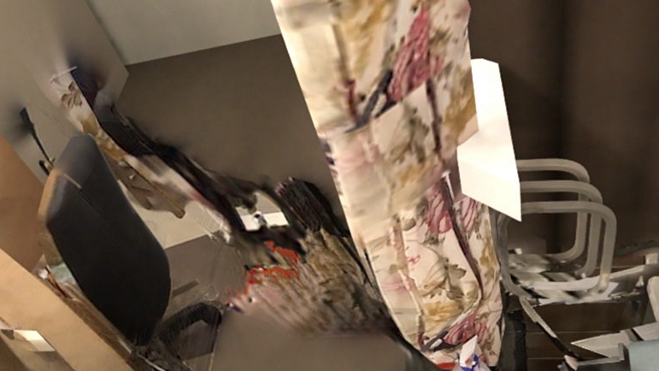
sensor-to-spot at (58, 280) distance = 1.4 m
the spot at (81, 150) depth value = 1.5 m
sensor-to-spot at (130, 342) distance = 1.7 m
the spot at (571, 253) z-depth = 1.1 m
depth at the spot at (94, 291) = 1.5 m
